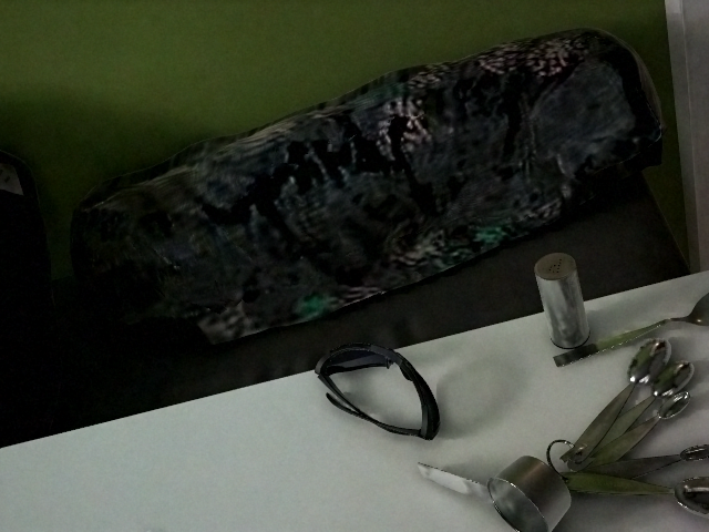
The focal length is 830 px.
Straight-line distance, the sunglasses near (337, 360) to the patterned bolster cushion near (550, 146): 47.1 cm.
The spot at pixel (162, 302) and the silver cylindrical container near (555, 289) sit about 66.8 cm from each other.
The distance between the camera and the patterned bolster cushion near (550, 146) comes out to 105.3 cm.
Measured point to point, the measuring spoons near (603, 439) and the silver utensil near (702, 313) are 14.5 cm apart.
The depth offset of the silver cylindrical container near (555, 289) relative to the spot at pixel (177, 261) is -49.1 cm.
